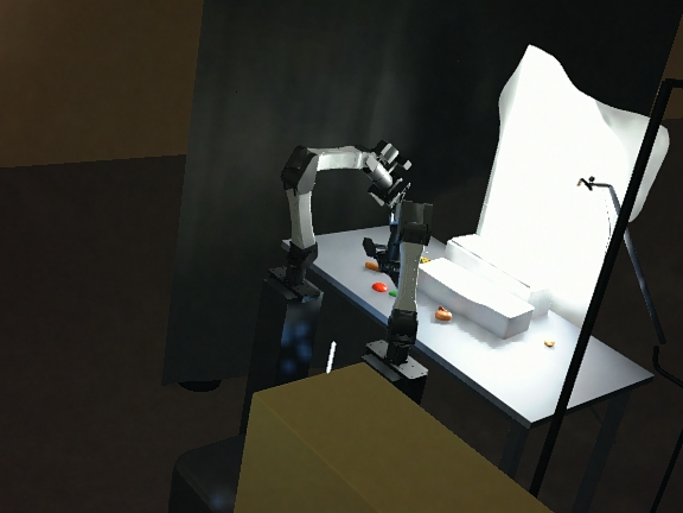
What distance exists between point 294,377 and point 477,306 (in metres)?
0.648

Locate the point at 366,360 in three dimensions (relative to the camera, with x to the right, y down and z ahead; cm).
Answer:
(7.3, 29.6, 259.7)

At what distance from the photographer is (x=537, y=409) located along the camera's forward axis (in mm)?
2515

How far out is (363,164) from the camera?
2.854 m

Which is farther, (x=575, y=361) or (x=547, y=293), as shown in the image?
(x=547, y=293)

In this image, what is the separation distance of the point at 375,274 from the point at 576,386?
2.623ft

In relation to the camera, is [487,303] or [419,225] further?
[487,303]

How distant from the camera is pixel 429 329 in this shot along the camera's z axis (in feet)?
9.280

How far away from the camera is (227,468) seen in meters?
2.857

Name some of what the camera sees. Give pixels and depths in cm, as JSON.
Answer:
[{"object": "white rectangular block", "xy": [458, 293], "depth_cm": 294.5}]

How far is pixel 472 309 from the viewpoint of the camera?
9.561 feet

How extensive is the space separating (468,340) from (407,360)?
30.7cm

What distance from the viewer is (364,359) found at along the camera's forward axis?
8.533 feet

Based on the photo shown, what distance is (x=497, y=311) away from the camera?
2845 mm

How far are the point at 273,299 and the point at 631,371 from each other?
114.4 centimetres

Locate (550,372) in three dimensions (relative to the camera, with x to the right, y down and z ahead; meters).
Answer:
(0.627, 0.346, 2.717)

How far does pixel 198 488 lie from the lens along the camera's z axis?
2753 millimetres

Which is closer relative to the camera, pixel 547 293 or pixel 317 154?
pixel 317 154
